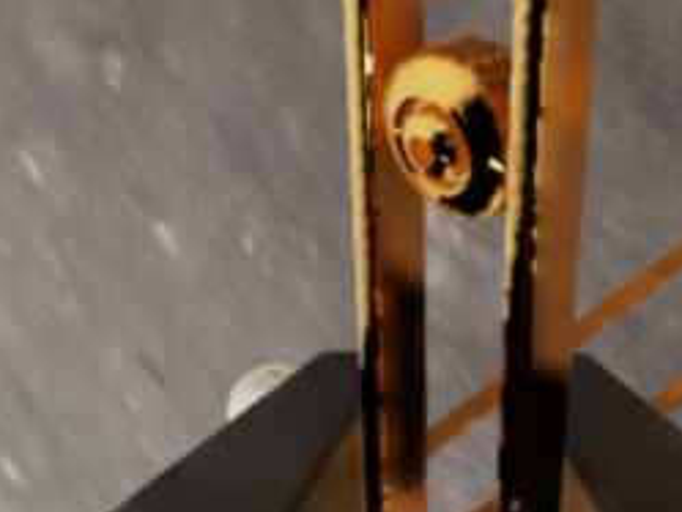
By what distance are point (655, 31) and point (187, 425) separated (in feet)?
1.031

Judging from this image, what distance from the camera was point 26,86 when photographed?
545 millimetres

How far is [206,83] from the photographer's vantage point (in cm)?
45.0

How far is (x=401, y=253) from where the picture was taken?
9.4cm

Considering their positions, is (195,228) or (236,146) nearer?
(236,146)

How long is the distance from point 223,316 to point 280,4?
0.459ft

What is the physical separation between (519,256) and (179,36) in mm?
379

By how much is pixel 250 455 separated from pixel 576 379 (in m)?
0.027

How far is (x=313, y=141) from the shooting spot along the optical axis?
420 millimetres

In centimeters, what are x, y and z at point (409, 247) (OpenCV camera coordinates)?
(0.4, -0.1, 9.4)

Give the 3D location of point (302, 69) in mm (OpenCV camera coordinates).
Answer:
(-10, -51, 408)

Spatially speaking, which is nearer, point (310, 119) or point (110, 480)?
point (310, 119)

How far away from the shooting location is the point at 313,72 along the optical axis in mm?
405

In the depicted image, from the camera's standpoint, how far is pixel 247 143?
447 mm

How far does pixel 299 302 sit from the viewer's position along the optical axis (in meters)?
0.465

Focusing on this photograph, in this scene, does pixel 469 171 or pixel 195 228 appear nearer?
pixel 469 171

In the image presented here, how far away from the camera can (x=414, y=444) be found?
0.105 metres

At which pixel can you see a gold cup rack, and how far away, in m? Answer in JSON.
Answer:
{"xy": [532, 138], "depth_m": 0.076}
